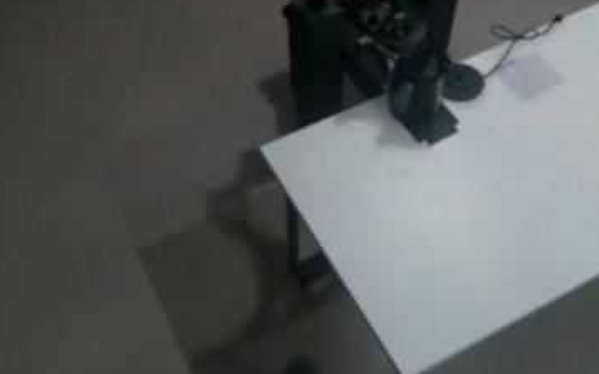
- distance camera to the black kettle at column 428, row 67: 193 cm
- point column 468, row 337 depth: 156 cm
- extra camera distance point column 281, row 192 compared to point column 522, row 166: 89 cm
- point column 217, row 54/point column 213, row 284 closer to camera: point column 213, row 284
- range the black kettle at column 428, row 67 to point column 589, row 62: 54 cm
